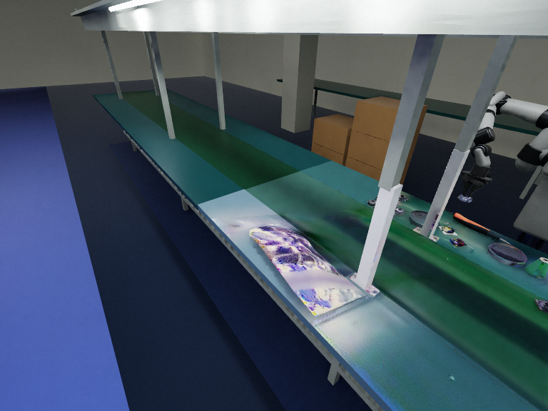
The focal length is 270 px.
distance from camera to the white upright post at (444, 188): 3.6ft.
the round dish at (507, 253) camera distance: 3.7ft.
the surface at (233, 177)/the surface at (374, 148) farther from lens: The surface at (374, 148).
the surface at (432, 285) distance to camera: 3.3ft.
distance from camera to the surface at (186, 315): 5.6ft.
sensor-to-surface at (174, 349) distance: 5.0ft.
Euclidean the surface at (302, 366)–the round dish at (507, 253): 3.7ft.
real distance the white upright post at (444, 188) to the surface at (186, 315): 5.3ft.
